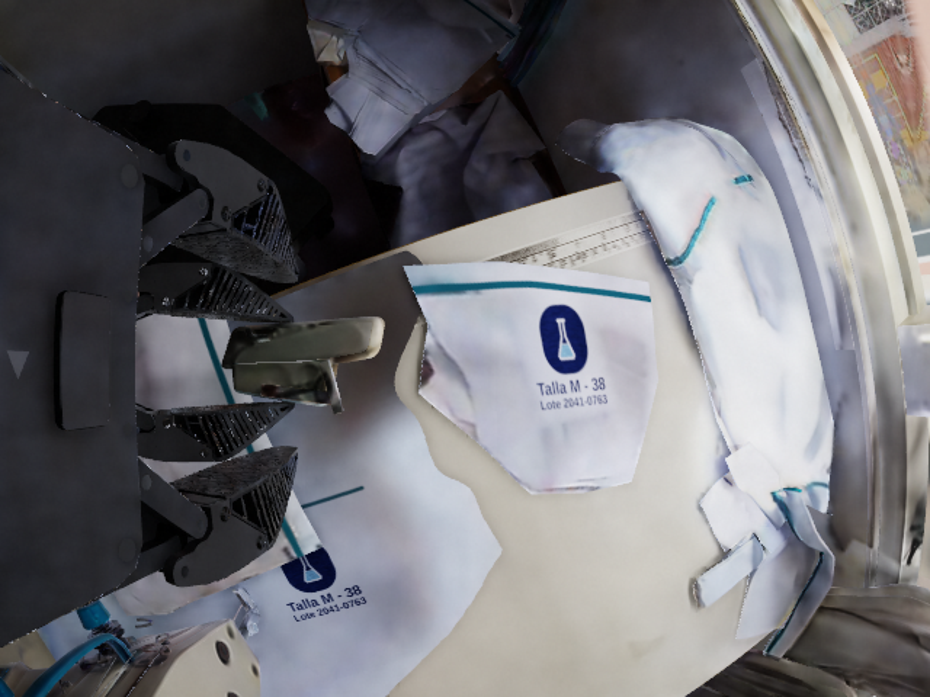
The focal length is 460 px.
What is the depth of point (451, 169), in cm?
64.4
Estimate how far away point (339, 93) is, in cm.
60.7
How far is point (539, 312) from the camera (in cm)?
33.7
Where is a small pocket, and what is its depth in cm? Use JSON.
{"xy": [536, 404], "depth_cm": 33.5}
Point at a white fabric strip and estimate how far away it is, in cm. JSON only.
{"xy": [786, 506], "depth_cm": 36.3}
